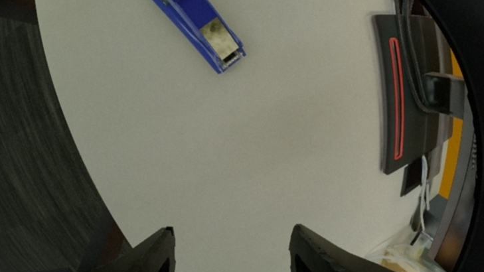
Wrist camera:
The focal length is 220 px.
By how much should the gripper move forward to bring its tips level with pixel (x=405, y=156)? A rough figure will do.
18 cm along the approach axis.

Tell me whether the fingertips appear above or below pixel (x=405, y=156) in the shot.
The fingertips appear below pixel (x=405, y=156) in the shot.

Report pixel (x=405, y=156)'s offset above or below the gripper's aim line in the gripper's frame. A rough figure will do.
The gripper's vertical error to pixel (x=405, y=156), expressed in its own frame, is 4 cm down.

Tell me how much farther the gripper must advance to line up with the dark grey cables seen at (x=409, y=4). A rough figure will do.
Looks like 19 cm.

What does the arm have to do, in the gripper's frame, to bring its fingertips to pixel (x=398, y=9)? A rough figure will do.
21 cm right, 17 cm up and 17 cm forward in the hand's frame.

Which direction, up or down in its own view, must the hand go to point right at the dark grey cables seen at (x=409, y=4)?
Nudge it up.

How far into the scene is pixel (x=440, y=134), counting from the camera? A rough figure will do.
Its depth is about 28 cm.

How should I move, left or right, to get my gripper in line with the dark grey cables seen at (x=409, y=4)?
Should be right.

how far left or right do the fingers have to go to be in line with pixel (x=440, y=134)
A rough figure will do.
From here, 39 cm right.

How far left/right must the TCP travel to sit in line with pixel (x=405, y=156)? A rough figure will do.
27 cm right, more or less.

